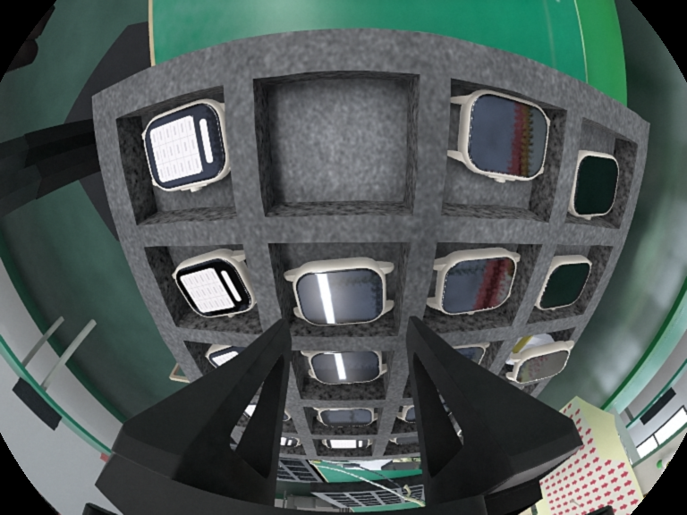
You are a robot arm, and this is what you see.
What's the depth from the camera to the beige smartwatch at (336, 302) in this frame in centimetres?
~13.6 cm
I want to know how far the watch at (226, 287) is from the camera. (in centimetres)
~13.2 cm
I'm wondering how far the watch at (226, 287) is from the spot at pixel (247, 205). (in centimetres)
~5.3 cm
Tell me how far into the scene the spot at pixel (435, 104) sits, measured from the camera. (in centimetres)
~8.2 cm
